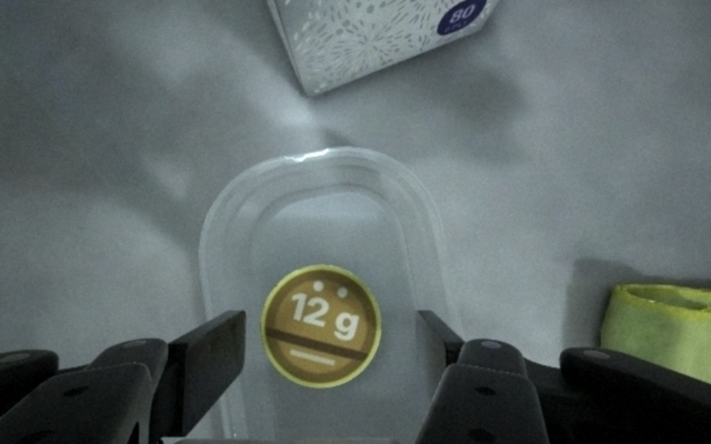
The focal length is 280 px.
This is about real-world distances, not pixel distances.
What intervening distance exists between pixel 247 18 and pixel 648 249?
0.275 m

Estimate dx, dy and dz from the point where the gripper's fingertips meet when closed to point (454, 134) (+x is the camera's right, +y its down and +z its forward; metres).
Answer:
(0.068, -0.097, 0.056)

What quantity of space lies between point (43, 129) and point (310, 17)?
0.579 feet

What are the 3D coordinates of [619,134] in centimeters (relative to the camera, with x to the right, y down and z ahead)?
(15.8, -5.2, 16.6)

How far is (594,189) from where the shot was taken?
164mm

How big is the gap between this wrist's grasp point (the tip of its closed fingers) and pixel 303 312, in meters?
0.014

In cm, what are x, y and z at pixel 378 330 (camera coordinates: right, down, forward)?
(0.9, 4.3, 11.1)

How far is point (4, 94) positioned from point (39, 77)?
0.88 inches

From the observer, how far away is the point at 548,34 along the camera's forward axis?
0.169m

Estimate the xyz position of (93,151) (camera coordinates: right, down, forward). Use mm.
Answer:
(-153, -41, 163)

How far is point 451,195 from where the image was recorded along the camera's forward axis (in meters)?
0.163

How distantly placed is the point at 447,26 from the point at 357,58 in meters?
0.052

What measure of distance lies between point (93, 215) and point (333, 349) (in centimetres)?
16.1

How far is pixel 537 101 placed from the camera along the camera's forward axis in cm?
16.7

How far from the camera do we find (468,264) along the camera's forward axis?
0.161 metres

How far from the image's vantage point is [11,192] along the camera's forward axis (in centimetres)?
16.1

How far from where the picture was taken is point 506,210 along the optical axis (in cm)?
16.3

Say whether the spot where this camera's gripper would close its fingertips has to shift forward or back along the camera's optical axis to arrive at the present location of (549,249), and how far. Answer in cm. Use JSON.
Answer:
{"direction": "forward", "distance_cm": 5.3}

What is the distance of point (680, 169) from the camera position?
166mm

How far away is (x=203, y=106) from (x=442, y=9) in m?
0.140

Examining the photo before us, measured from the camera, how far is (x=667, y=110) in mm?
167

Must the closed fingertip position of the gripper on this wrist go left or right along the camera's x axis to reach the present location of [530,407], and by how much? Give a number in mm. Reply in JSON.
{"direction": "right", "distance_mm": 29}
